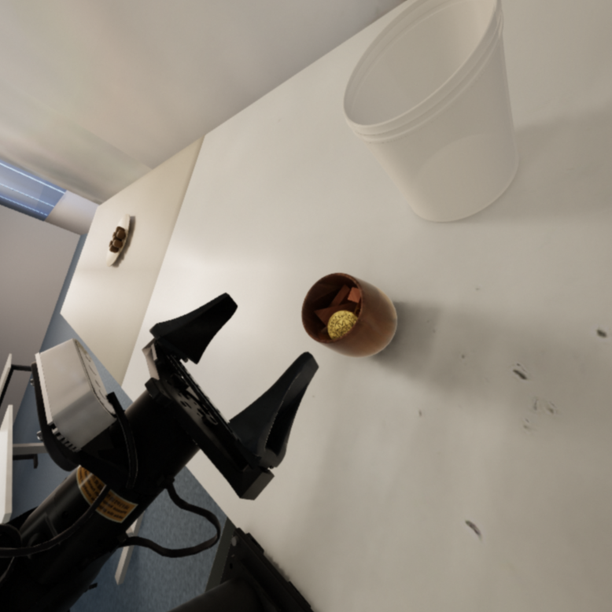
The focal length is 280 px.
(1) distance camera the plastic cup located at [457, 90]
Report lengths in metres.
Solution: Estimated at 0.184 metres.
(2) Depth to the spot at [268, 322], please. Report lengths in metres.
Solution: Looks like 0.420 metres.
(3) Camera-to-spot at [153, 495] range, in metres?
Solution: That's 0.177 metres.
